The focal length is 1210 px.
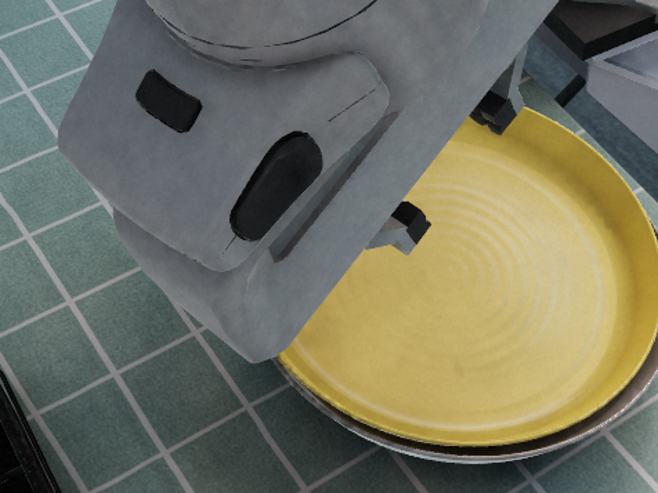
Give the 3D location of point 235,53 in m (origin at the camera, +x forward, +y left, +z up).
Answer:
(0.300, 0.023, 0.048)

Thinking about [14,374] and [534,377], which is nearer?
[534,377]

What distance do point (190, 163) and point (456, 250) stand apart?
0.250 metres

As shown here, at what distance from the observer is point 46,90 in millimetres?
670

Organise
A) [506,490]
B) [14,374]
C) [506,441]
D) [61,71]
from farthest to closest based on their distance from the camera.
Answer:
[61,71] > [14,374] > [506,490] > [506,441]

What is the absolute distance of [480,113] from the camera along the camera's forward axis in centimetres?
45.0

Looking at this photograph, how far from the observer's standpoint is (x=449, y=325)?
520 mm

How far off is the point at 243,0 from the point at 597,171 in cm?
31.4

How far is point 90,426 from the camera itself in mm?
533

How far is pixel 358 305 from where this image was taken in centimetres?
52.1

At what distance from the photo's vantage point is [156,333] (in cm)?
56.2

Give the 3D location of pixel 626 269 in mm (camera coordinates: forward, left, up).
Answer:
(541, -135, -11)

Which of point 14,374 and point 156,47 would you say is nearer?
point 156,47

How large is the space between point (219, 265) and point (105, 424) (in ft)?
0.775

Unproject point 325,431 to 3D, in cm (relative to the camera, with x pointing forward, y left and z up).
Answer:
(52.5, 0.1, -8.0)

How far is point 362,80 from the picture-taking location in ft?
1.002

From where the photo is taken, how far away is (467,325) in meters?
0.521

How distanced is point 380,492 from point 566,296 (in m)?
0.120

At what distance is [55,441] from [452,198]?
0.206 metres

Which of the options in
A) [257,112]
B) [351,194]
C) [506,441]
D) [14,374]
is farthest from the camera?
[14,374]

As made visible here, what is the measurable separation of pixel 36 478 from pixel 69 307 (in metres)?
0.214

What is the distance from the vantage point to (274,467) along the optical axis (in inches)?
20.27
